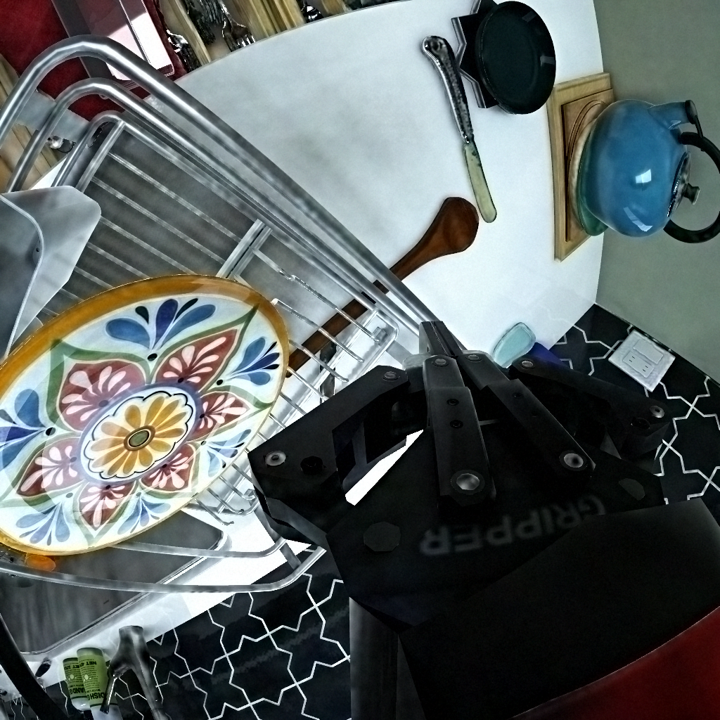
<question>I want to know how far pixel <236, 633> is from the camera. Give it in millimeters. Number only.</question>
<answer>521</answer>
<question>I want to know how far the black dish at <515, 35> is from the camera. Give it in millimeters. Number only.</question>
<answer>252</answer>
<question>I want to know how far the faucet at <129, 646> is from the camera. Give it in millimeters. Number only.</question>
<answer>437</answer>
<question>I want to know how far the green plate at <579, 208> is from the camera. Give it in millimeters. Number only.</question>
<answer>418</answer>
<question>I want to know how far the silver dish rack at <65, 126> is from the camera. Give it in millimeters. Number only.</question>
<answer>120</answer>
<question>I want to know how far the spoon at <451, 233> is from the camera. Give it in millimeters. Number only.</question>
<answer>373</answer>
